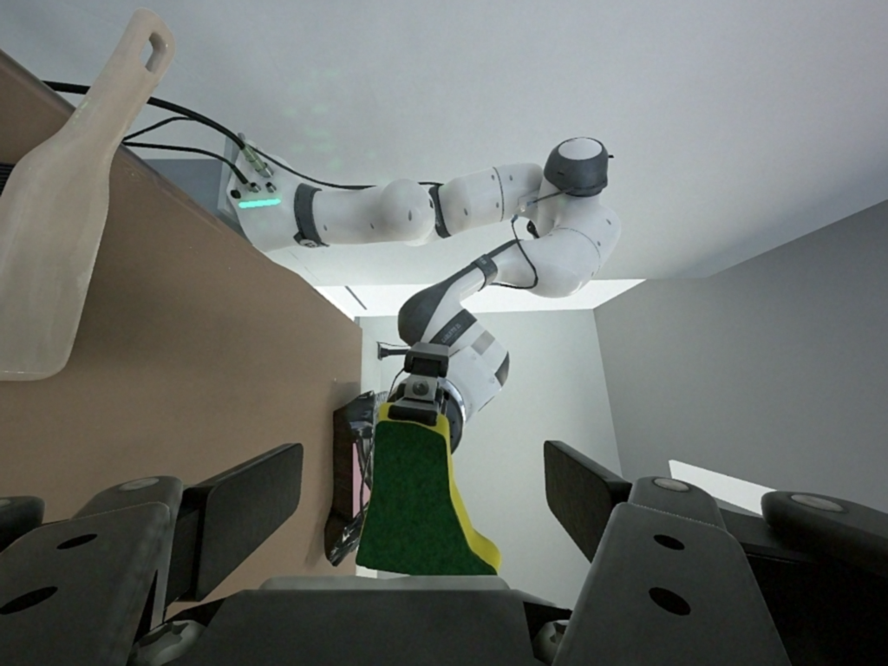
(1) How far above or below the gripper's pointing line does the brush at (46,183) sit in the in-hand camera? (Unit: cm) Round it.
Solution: up: 15
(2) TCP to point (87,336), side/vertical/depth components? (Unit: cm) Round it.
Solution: left: 28, up: 6, forward: 10
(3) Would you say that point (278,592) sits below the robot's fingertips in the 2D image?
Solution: yes
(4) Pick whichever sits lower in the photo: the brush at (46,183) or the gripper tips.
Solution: the gripper tips
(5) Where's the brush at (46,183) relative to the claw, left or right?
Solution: left
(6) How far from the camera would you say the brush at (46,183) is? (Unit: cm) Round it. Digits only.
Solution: 16
